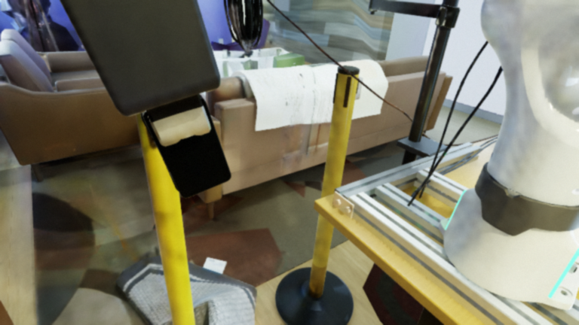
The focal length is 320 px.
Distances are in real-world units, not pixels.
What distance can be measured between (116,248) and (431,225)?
159.2cm

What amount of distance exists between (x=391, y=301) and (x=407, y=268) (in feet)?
3.56

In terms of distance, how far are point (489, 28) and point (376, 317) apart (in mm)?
1303

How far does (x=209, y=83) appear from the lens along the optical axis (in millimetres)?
84

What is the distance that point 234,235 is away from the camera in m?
1.76

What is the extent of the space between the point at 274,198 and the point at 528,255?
5.730 feet

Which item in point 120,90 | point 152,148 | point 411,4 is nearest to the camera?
point 120,90

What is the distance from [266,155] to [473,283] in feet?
4.85

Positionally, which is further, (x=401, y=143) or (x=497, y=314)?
(x=401, y=143)

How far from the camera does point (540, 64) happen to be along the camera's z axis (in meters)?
0.33

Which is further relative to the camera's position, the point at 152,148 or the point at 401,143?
the point at 401,143

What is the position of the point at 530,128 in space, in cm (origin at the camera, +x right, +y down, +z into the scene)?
(26.3, -3.7, 34.9)

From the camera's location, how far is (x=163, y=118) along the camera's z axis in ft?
0.32

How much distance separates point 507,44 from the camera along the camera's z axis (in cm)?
35.7

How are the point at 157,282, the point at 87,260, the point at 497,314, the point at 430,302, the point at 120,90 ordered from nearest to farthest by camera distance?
1. the point at 120,90
2. the point at 497,314
3. the point at 430,302
4. the point at 157,282
5. the point at 87,260

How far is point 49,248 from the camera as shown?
1.60 m

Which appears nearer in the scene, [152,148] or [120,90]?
[120,90]

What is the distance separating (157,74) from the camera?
0.08 m

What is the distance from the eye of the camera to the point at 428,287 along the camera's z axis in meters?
0.47

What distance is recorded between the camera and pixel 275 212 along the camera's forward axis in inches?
77.23

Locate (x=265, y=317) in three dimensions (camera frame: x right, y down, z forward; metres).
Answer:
(-0.100, 0.651, 1.343)

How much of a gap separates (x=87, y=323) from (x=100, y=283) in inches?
7.95

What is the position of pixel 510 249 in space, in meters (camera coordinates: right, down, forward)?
(0.275, 0.108, 0.397)
